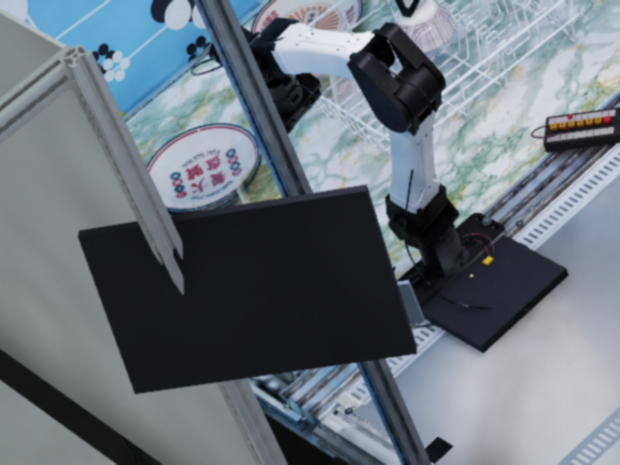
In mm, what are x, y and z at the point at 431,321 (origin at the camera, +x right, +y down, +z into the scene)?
(177, 130, 4081)

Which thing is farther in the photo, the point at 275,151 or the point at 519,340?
the point at 519,340

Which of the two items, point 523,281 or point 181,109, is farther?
point 181,109

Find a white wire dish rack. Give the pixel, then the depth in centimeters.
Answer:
[494,80], 432.7 centimeters

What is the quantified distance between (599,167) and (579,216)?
105 millimetres

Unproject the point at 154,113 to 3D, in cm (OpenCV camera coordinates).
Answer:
(-25.9, -19.8, 463.4)

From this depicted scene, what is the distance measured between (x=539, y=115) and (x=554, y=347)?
503mm

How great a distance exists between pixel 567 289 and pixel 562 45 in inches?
21.54

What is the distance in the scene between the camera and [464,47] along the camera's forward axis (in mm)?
4510

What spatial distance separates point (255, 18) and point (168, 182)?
381 mm

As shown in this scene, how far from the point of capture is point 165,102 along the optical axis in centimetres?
464.6

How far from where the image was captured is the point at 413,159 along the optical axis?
3.942 meters

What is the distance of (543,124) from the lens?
4.320m

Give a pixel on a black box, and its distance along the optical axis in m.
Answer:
(583,131), 4.251 m

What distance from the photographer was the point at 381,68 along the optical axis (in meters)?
3.824

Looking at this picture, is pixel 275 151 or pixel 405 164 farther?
pixel 405 164

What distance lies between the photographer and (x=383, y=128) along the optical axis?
14.530 ft

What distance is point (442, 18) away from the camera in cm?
433.8

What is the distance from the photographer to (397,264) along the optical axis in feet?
13.768
